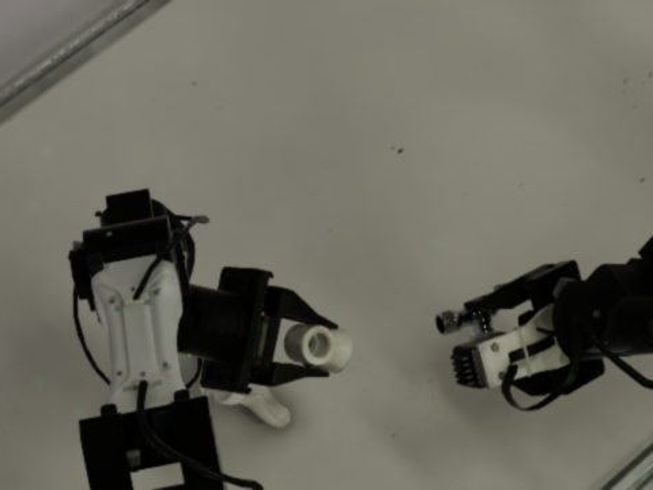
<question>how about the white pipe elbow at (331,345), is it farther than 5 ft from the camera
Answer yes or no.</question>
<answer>Yes.</answer>
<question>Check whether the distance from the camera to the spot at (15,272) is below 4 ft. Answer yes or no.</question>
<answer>No.</answer>
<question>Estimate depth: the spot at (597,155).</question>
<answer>7.0 ft.</answer>
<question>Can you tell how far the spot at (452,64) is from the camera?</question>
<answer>7.3 ft.</answer>
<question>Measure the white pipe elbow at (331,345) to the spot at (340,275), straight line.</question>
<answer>0.8 ft.</answer>
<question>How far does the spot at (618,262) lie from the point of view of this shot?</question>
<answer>6.8 ft.</answer>
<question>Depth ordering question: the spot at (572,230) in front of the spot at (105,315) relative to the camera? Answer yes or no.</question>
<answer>No.</answer>
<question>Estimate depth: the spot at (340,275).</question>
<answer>6.9 ft.</answer>
